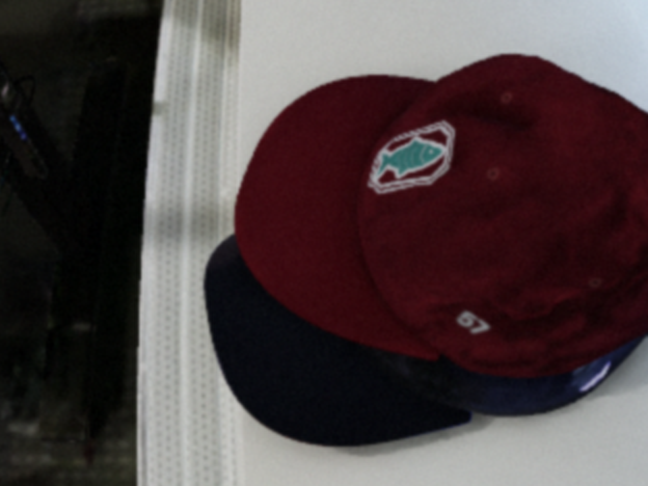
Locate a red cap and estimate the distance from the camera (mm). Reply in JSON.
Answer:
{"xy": [503, 229], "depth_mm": 407}

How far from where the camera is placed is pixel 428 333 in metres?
0.436

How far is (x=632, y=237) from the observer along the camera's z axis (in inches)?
15.60

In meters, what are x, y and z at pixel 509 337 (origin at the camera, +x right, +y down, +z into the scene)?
(0.097, 0.050, 0.418)

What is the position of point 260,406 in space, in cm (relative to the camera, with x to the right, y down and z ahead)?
(-3.6, 9.0, 44.4)

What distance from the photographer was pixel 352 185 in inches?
18.36

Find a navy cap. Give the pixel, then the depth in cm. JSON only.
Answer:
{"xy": [298, 374], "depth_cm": 44.5}

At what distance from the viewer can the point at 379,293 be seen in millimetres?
444

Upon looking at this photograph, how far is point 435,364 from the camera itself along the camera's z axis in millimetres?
440

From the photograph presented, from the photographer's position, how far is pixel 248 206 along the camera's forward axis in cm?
48.2

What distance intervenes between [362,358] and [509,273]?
0.097m

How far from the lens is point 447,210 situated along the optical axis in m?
0.415

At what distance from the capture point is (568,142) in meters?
0.409

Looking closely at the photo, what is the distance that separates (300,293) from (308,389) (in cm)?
5.3
